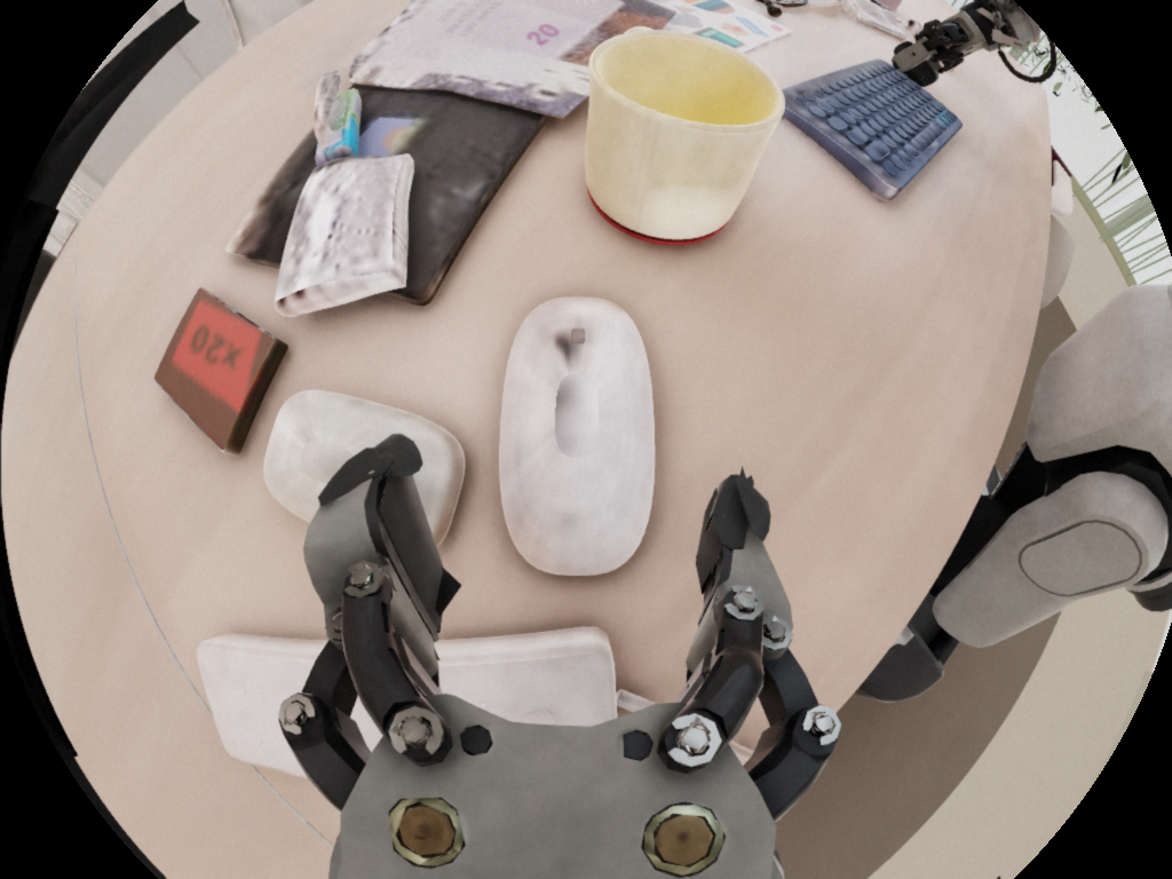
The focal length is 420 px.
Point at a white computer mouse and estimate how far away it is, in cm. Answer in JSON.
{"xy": [596, 514], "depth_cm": 16.4}
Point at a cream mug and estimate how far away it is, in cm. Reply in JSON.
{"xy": [676, 152], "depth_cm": 14.6}
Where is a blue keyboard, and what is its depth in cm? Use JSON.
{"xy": [858, 131], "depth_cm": 22.4}
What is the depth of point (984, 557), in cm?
31.5
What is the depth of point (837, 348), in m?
0.21
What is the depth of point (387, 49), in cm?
22.5
